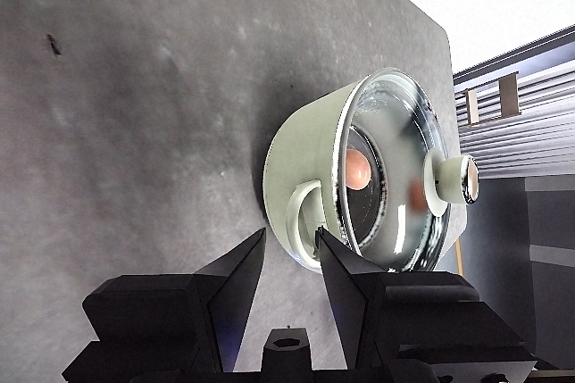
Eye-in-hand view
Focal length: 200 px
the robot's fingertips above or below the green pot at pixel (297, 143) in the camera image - below
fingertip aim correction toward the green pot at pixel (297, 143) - 5 millimeters right, then 52 millimeters up
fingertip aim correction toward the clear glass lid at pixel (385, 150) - 75 millimeters right, then 50 millimeters up
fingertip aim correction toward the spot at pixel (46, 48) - 187 millimeters left, then 124 millimeters up
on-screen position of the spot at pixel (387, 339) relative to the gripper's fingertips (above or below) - below
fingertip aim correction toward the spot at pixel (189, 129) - 109 millimeters left, then 63 millimeters up
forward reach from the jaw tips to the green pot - 79 millimeters
